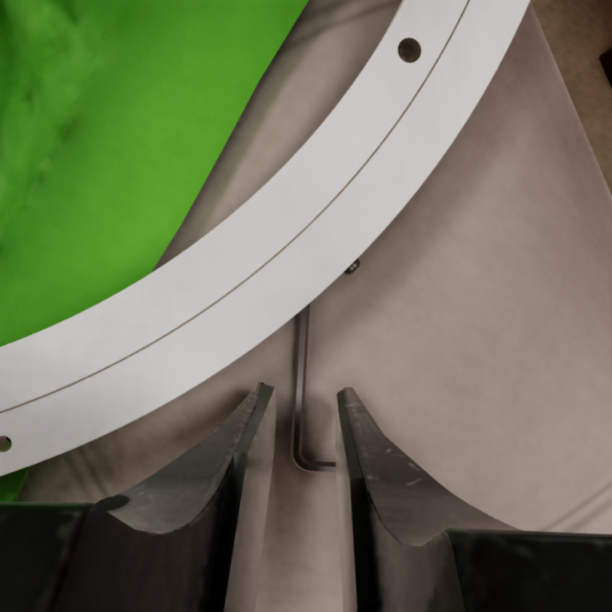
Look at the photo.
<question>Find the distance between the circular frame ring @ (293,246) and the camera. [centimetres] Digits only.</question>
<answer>12.4</answer>
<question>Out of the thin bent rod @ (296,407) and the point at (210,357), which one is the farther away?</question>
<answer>thin bent rod @ (296,407)</answer>
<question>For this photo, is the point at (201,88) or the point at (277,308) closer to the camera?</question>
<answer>point at (277,308)</answer>
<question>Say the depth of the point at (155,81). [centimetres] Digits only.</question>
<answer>15.1</answer>
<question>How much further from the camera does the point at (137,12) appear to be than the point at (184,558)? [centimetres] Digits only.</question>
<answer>8.6</answer>
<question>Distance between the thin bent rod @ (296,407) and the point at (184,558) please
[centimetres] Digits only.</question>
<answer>9.6</answer>
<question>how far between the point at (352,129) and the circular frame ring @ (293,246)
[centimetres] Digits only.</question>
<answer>3.1</answer>
